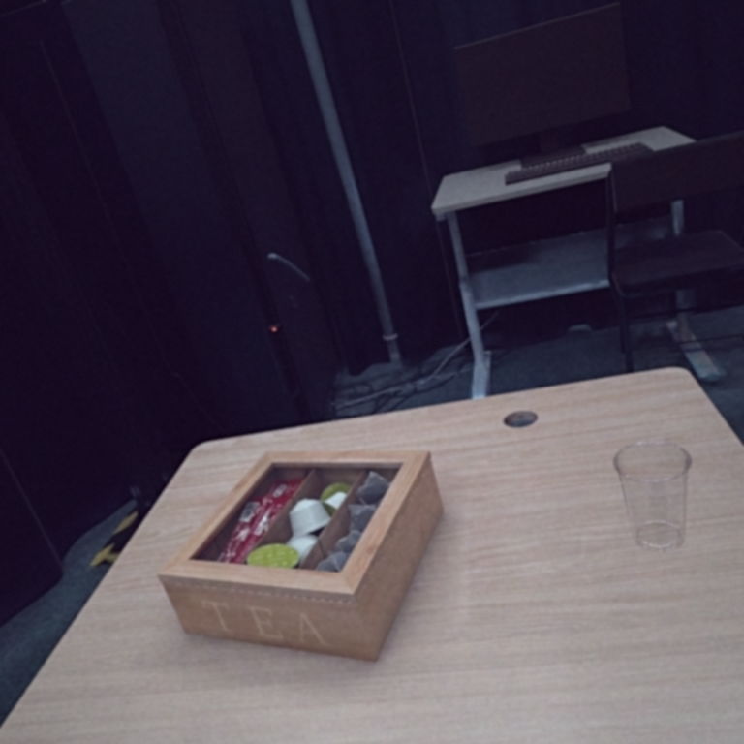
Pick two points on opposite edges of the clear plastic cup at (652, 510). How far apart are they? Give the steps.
Physical span ≈ 10.9 cm
Endpoints: (652, 441), (652, 551)
Span in the image = 551 - 441 = 110 px
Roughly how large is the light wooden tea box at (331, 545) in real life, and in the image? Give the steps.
Physical span ≈ 25.0 cm
Endpoints: (199, 526), (422, 559)
Span in the image = sqrt((422 - 199)^2 + (559 - 526)^2) = 225 px
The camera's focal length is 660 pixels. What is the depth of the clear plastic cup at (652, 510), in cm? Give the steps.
Distance from the camera = focal length * physical span / span in the image = 660 * 10.9 / 110 = 65.4 cm
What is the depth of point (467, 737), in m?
0.526
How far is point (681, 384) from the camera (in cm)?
93.1
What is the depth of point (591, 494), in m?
0.760
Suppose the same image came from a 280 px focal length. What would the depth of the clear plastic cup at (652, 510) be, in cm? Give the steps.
Distance from the camera = focal length * physical span / span in the image = 280 * 10.9 / 110 = 27.7 cm
